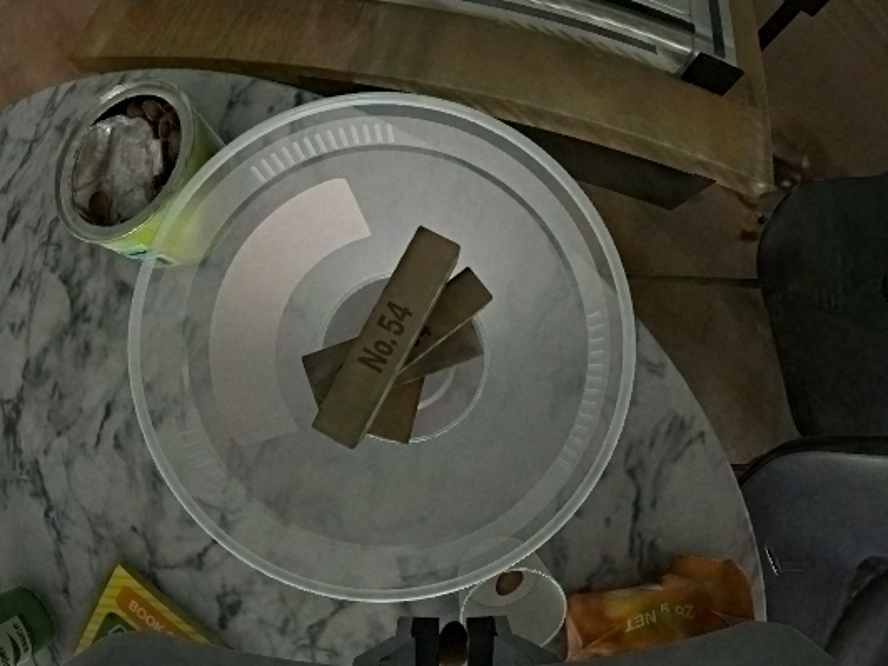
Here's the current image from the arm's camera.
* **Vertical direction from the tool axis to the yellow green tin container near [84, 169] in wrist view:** up
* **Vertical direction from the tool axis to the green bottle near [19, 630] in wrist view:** down
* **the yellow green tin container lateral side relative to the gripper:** left
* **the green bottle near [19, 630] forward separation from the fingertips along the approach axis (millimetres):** 30
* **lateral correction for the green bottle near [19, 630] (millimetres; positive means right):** -271
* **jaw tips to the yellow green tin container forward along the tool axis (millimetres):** 17
